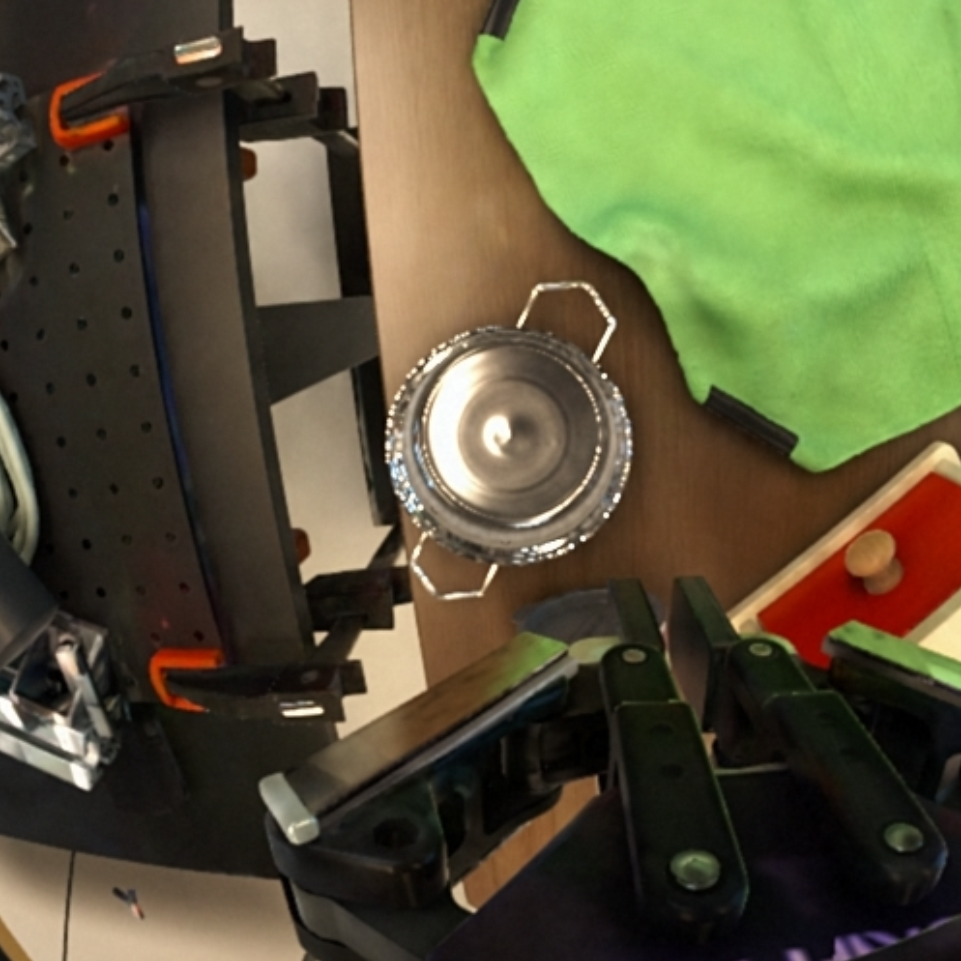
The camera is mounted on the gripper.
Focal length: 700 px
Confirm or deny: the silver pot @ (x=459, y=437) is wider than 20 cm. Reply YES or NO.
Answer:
NO
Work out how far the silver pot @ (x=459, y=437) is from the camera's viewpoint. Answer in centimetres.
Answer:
about 31.2 cm
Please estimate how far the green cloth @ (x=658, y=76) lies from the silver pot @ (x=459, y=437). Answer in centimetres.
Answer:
about 18.2 cm
